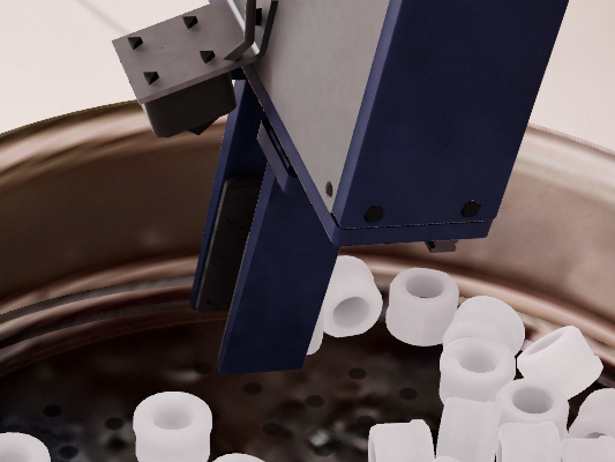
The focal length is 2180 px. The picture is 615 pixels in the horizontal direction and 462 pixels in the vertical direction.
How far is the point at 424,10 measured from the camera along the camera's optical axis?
0.501m

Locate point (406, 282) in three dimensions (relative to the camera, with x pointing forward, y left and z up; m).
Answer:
(0.717, -0.033, -0.017)

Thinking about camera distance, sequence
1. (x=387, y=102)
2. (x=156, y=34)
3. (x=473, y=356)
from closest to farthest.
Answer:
(x=387, y=102) < (x=156, y=34) < (x=473, y=356)

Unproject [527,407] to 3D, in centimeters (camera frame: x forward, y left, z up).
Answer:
(68.0, -6.9, -5.5)

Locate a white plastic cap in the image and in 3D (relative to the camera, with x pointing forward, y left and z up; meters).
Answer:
[554,365], at (0.680, -0.077, -0.042)

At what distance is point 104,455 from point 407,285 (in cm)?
11.9

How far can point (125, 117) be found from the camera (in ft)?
2.245

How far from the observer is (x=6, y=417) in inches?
26.84

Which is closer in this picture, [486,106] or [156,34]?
[486,106]

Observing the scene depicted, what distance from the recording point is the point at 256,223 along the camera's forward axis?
0.614 metres

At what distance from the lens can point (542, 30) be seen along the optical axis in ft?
1.698

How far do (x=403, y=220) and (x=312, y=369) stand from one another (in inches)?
6.69

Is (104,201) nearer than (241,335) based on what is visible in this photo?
No

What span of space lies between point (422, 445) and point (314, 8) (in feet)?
0.524

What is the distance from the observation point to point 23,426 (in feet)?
2.226

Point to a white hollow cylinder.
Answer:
(417, 283)

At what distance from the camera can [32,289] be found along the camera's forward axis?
70.0 cm

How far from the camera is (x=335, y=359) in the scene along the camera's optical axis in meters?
0.710

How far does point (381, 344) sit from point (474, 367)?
1.58 inches
